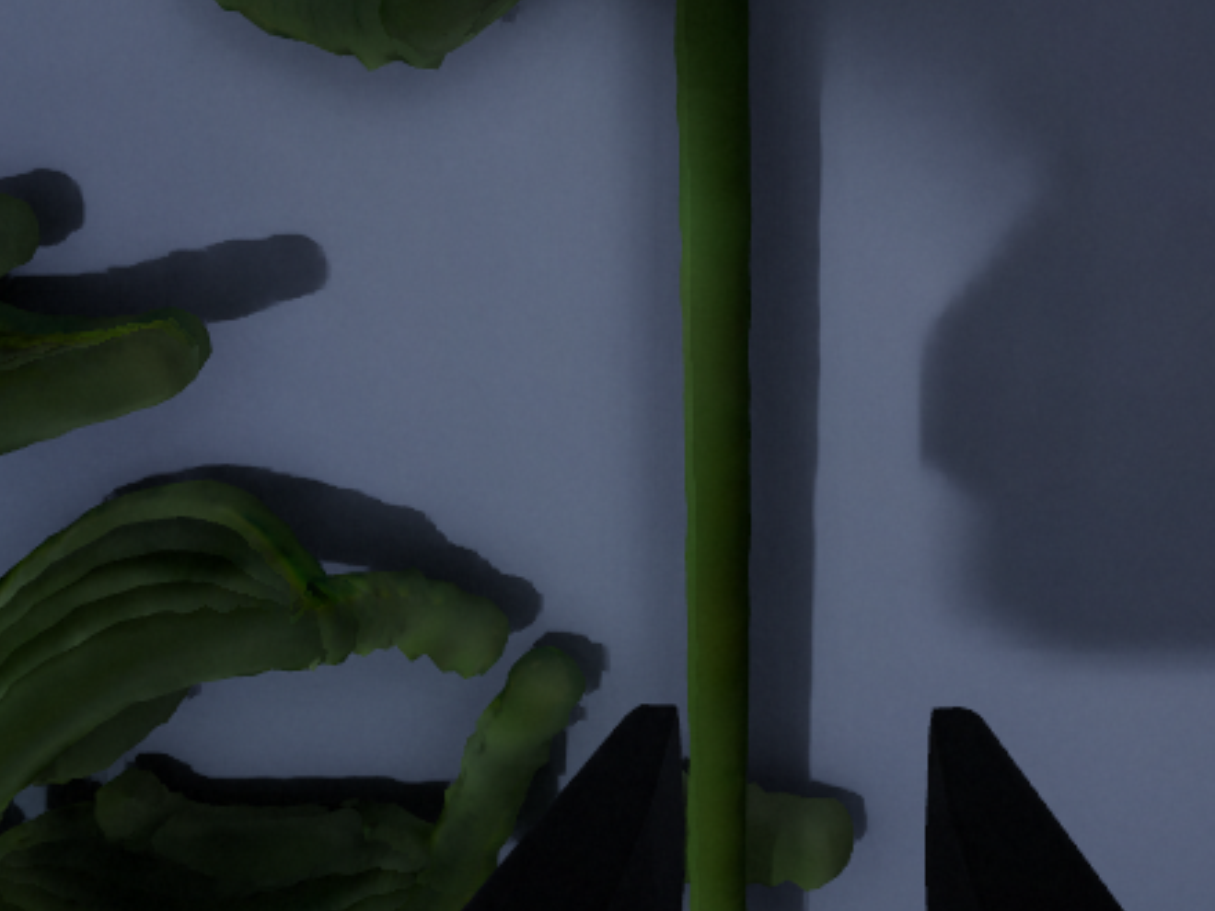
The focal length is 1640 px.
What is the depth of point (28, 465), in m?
0.16
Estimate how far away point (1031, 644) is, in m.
0.16
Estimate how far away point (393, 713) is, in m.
0.17
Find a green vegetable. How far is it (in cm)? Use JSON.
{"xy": [299, 835], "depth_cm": 16.6}
